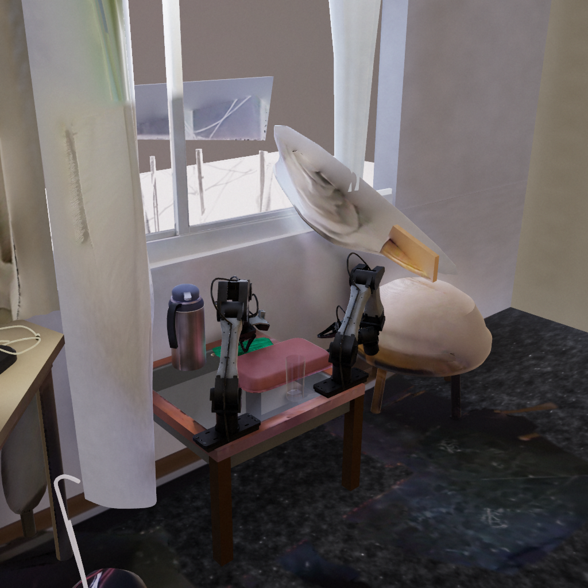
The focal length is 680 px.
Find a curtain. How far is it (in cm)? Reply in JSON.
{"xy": [70, 44], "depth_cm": 168.9}
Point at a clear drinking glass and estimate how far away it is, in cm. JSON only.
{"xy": [293, 373], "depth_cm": 211.0}
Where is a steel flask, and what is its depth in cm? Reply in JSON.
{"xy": [193, 327], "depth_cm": 228.3}
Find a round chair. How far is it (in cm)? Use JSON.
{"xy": [442, 322], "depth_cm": 265.1}
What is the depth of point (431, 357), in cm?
262.7
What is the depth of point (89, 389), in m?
2.029
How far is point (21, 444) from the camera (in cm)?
201.1
